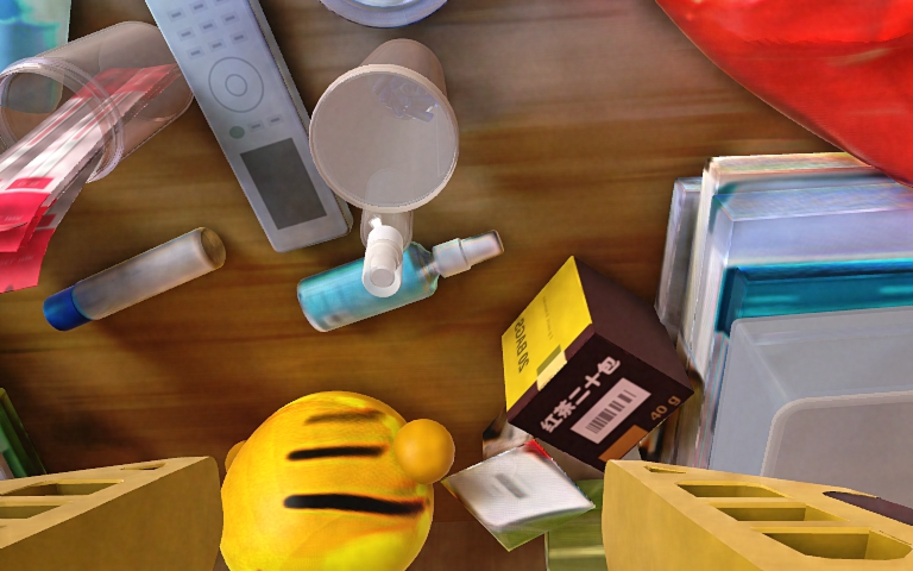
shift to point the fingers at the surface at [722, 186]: 15 cm to the right; 3 cm up.
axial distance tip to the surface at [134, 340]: 35 cm.
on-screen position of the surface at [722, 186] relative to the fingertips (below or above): Above.
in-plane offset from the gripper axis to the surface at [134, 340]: 22 cm to the left; 9 cm down.
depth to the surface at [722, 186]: 36 cm.
